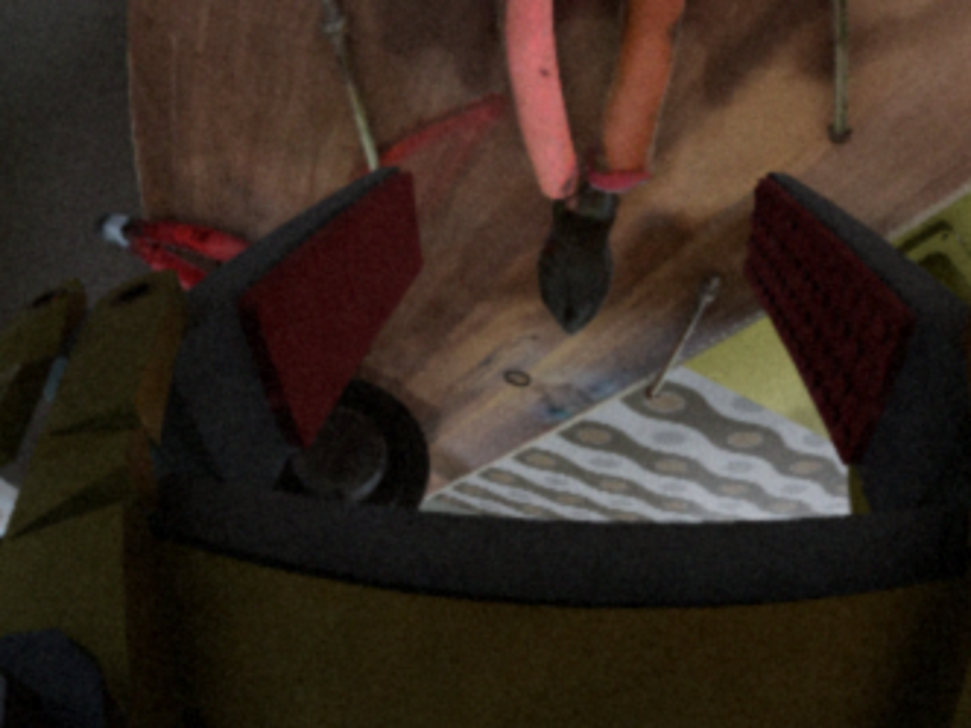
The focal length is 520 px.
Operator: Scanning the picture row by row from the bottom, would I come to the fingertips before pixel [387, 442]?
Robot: no
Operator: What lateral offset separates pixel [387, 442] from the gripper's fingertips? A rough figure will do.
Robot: 5 in to the left
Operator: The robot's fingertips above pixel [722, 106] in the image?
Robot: no
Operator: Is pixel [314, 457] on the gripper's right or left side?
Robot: left
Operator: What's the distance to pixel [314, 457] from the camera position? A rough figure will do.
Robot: 12 in
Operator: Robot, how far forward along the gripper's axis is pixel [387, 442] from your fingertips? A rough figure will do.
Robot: 5 in
